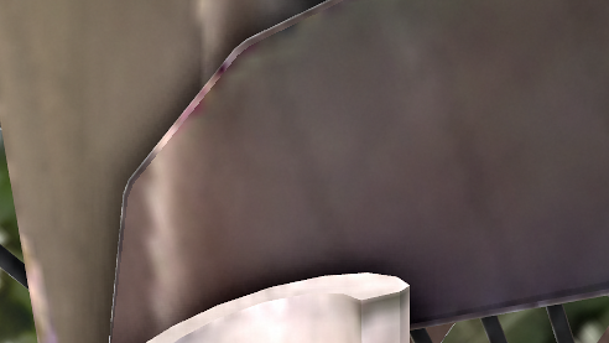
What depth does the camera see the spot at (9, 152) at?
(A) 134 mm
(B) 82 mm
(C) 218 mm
B
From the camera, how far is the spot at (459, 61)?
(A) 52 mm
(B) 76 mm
B
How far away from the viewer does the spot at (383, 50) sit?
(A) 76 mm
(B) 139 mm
A
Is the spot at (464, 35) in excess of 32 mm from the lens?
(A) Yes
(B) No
A
